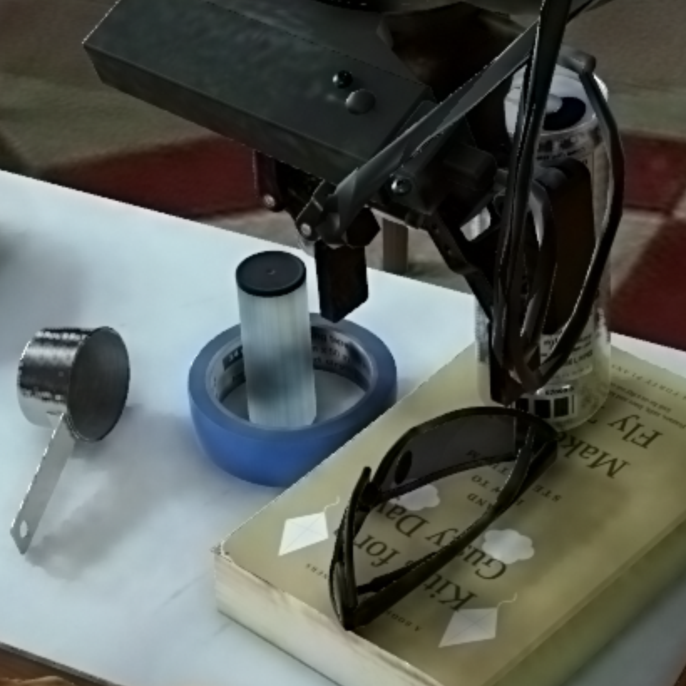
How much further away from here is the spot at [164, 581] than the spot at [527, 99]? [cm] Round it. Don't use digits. Forty-six centimetres.
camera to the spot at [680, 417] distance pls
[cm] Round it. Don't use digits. One hundred twelve centimetres.
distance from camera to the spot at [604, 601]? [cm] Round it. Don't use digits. One hundred five centimetres.
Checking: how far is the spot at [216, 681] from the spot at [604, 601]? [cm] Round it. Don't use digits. Sixteen centimetres.
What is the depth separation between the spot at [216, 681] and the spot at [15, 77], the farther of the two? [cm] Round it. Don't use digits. One hundred fourteen centimetres.
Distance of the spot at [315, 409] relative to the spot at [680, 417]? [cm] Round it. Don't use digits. Seventeen centimetres.
